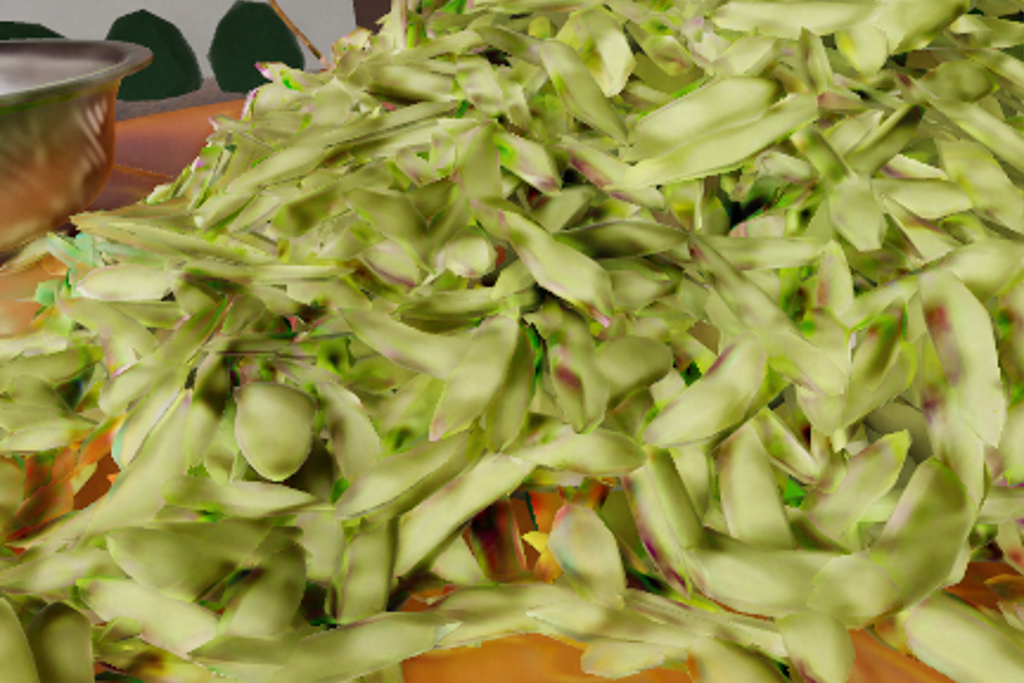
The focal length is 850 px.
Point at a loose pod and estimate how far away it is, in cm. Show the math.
Location: (278, 432)
Endpoints: (235, 431), (310, 431)
Apparent size = 310 − 235 = 75 px
Physical size ≈ 1.5 cm
Distance from the camera = focal length × physical size / apparent size = 850 × 1.5 / 75 = 17.0 cm
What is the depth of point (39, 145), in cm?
36.5
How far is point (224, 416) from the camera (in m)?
0.193
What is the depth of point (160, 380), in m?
0.205
